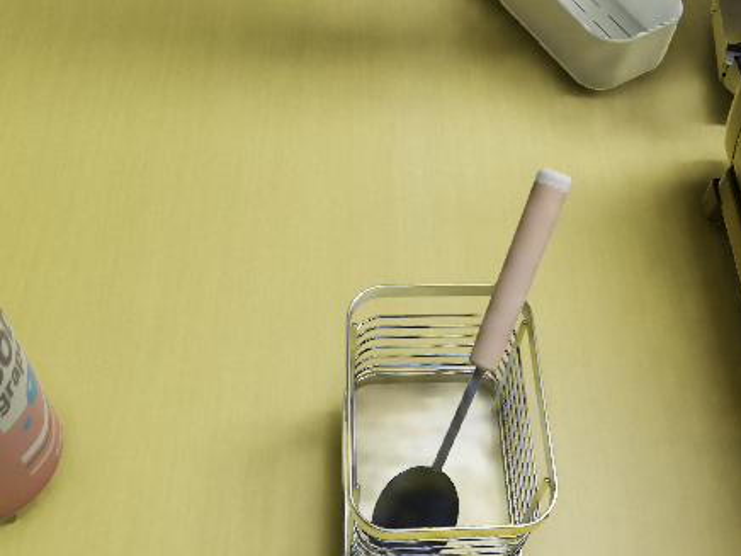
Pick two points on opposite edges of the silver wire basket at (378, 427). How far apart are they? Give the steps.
Real span ≈ 7.9 cm
Edges: (341, 441), (551, 441)
Span in the image = 551 - 341 = 210 px
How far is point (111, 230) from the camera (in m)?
0.51
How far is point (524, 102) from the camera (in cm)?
59.9
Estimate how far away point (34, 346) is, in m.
0.47
